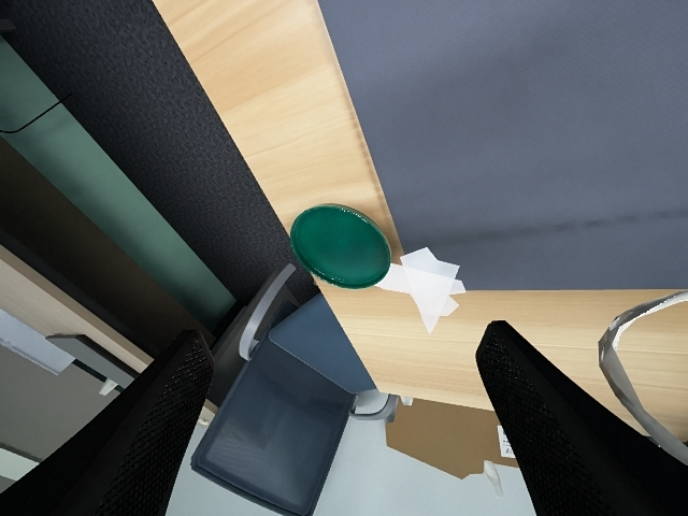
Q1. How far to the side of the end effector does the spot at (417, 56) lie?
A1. right by 3.8 centimetres

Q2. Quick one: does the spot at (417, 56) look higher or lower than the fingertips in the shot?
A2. higher

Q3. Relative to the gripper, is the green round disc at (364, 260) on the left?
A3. nope

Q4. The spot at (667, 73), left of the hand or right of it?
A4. right

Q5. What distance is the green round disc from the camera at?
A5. ~23.6 centimetres

